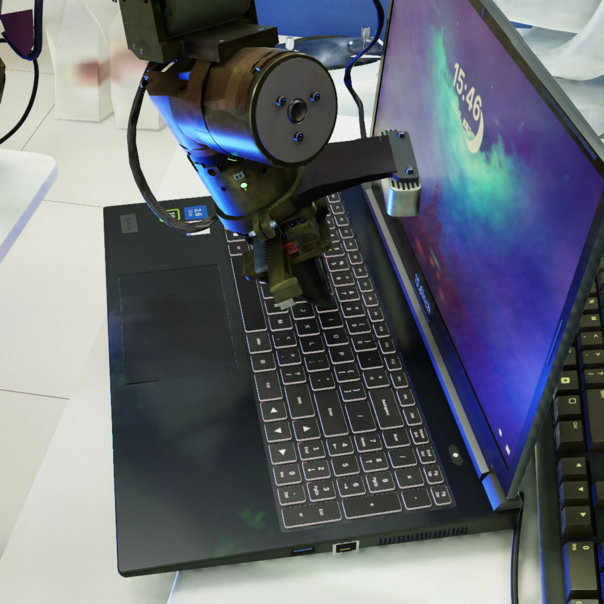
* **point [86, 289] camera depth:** 199.2 cm
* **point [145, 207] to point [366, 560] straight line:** 36.9 cm
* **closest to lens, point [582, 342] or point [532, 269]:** point [532, 269]
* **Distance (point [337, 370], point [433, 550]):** 14.0 cm
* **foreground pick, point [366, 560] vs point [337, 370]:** point [366, 560]
